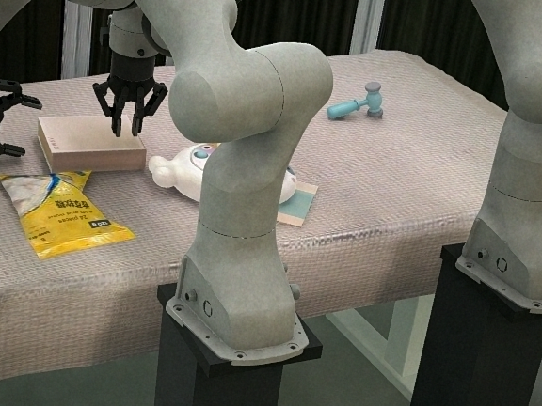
Is the spot at pixel x=115, y=338 farther from the camera than the light blue hammer at x=374, y=94, or is it the other way around? Return JSON.
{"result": "light blue hammer at x=374, y=94"}
What's the depth of the yellow white snack bag at x=37, y=201 in this frame (metres)? Return JSON.
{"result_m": 1.81}
Determine the distance from the spot at pixel x=38, y=314 to the spot at pixel x=361, y=175. Measure in metres. Return JSON.
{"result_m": 0.71}
Is the spot at pixel x=418, y=116 less than 1m out from the lens? Return JSON.
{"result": false}
Which of these is closer to the viewer: the spot at pixel x=141, y=48 or the spot at pixel x=249, y=137? Return JSON.
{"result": "spot at pixel x=249, y=137"}
The yellow white snack bag at x=37, y=201 and the light blue hammer at x=374, y=94: distance (metres)? Return JSON.
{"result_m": 0.82}
